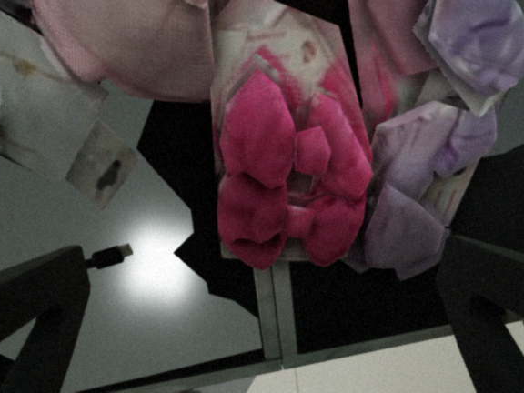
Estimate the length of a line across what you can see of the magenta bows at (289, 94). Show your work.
Real span ≈ 12.6 cm
Endpoints: (285, 4), (298, 261)
Span in the image = √((298 − 285)² + (261 − 4)²) = 257 px
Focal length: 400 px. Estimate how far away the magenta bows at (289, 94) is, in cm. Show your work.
Depth = focal length × real span / span in the image = 400 × 12.6 / 257 = 19.6 cm
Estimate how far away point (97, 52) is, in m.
0.16
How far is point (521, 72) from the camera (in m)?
0.17
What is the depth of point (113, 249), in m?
0.21
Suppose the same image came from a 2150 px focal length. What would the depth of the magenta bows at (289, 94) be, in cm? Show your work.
Depth = focal length × real span / span in the image = 2150 × 12.6 / 257 = 105.4 cm
